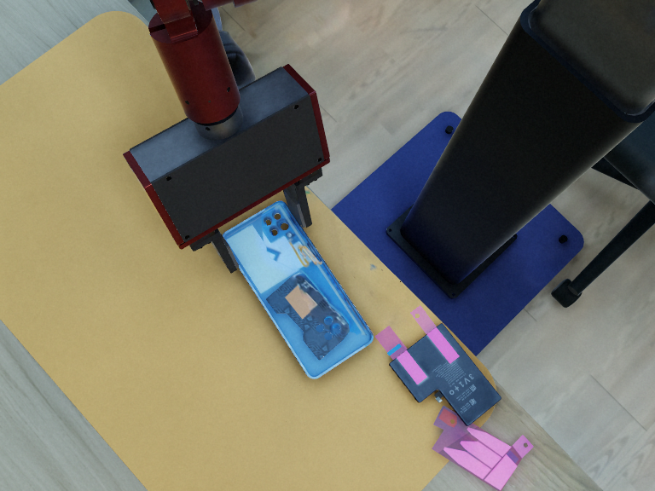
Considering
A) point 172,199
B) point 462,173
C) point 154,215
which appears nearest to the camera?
point 172,199

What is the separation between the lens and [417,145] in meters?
1.482

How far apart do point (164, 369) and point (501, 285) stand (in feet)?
3.050

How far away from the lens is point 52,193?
671mm

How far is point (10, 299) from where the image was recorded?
64.0 centimetres

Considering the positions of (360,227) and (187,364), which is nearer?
(187,364)

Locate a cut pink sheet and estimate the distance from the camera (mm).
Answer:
(462, 438), 629 mm

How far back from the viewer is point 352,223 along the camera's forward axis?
1.424m

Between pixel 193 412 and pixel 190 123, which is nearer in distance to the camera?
pixel 190 123

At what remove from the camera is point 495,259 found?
1423 millimetres

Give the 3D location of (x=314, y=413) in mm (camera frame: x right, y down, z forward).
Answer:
(-12, 155, 630)

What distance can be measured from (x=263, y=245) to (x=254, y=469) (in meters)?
0.205

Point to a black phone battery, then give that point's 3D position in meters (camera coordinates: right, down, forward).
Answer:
(466, 394), at (0.129, 0.138, 0.635)

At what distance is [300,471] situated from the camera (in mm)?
615

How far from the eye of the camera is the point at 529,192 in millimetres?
906

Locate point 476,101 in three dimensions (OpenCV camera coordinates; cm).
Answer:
(18.7, -18.1, 85.9)

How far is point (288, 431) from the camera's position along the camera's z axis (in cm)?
62.4

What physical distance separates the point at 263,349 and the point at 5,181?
0.303 metres

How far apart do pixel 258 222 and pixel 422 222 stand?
656 millimetres

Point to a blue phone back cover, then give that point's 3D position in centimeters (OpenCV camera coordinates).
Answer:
(286, 255), at (-3.9, 0.9, 65.3)
